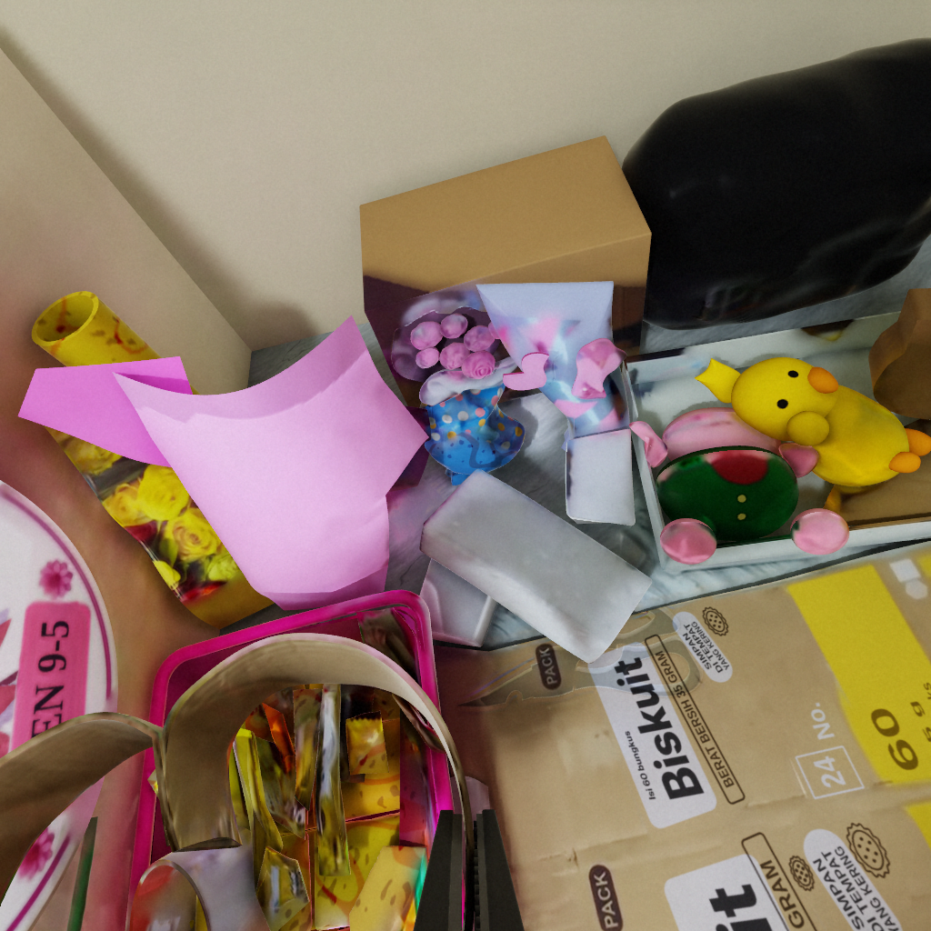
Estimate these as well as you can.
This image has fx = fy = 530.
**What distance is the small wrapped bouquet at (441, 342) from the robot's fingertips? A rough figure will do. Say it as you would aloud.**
Thirty-eight centimetres.

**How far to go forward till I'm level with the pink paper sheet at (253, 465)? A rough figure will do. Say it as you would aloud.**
Thirteen centimetres.

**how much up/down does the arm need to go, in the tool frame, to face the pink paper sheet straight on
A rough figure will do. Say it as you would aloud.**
Up: fourteen centimetres.

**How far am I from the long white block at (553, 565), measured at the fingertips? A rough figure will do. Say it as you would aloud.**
Twenty-five centimetres.

